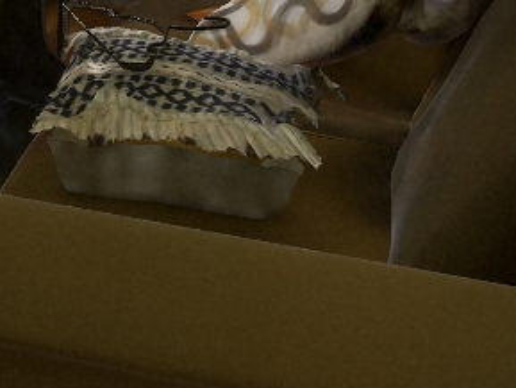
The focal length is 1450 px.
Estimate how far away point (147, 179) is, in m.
2.111
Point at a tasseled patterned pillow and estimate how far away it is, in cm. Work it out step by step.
Pixel: (222, 88)
Opposite edges: (46, 104), (308, 141)
Span in the image = √((308 − 46)² + (141 − 104)²) = 265 px
Physical span ≈ 39.8 cm
Distance = focal length × physical span / span in the image = 1450 × 39.8 / 265 = 217.8 cm
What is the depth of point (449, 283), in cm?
157.2
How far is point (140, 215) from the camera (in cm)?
210.7
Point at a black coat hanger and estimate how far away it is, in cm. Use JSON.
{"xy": [165, 29], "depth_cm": 230.2}
